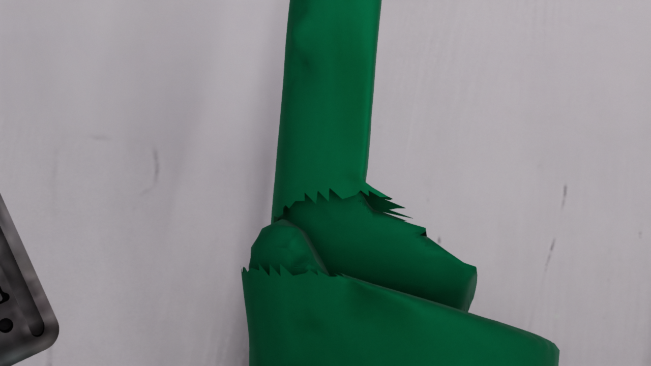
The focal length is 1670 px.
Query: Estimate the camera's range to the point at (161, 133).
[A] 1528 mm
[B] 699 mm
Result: [B] 699 mm
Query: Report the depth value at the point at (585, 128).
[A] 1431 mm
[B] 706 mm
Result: [B] 706 mm
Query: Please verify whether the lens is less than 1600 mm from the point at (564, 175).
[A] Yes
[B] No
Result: [A] Yes
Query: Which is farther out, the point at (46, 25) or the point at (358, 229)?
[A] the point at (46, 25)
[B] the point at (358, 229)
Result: [A] the point at (46, 25)
